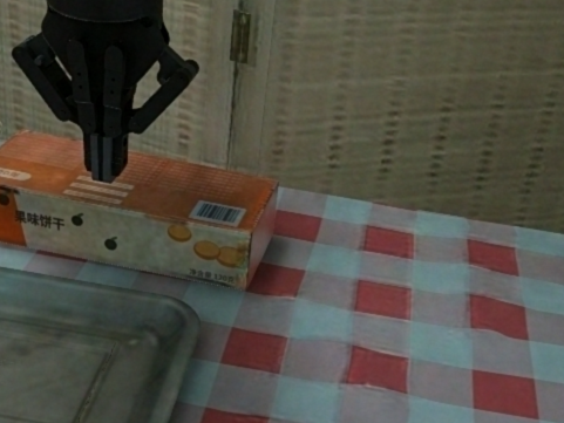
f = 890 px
- Is the surface at (40,106) or the silver metal tray located at (13,415) the nearer one?
- The silver metal tray located at (13,415)
- How far does the camera sit from the surface at (189,99)?
- Approximately 89cm
- What's the range from the camera to the surface at (58,229)?
- Approximately 65cm
